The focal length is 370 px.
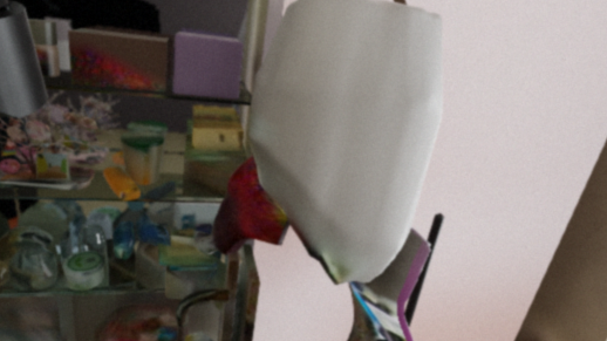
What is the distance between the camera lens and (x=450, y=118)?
1.02 metres

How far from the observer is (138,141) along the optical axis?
90.0cm

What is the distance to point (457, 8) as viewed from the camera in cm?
90.5

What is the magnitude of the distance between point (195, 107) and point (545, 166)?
1053mm

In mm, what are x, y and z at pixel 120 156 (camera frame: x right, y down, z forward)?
(-505, -39, 987)

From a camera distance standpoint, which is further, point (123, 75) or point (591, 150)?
point (591, 150)

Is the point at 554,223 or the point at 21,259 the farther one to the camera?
the point at 554,223

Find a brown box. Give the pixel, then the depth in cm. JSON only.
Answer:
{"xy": [88, 55], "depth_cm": 75.7}

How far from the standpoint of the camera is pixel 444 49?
93.8cm

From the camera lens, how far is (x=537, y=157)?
1154 mm

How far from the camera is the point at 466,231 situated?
1200 mm

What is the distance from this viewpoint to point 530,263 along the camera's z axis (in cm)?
133.4

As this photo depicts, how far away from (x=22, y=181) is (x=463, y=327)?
1445 mm

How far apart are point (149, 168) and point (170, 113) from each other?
0.16 metres

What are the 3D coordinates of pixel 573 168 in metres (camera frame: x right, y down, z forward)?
(0.829, -0.009, 1.210)

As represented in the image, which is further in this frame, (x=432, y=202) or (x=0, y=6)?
(x=432, y=202)

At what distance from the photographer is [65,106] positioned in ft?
2.96

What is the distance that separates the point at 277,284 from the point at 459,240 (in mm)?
589
